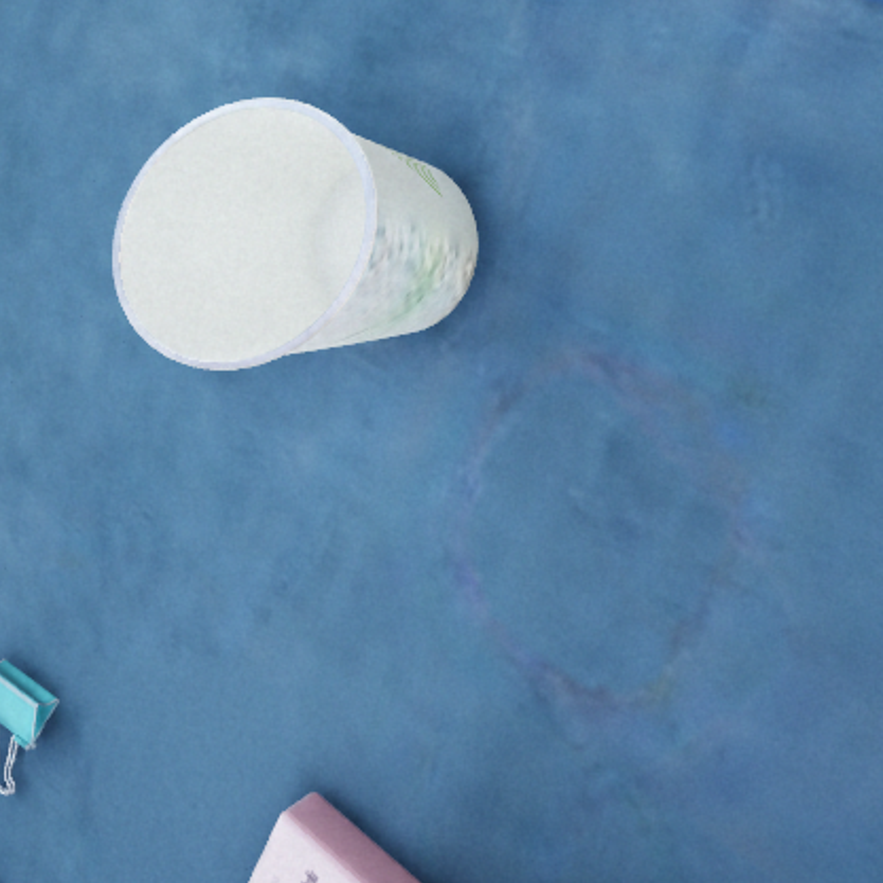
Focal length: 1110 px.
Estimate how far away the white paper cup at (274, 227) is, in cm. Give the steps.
Physical span ≈ 9.7 cm
Endpoints: (112, 262), (459, 188)
Span in the image = √((459 - 112)² + (262 - 188)²) = 355 px
Depth = focal length × physical span / span in the image = 1110 × 9.7 / 355 = 30.3 cm
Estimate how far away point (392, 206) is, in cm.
26.4
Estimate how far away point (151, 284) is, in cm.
29.7
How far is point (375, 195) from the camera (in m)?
0.25
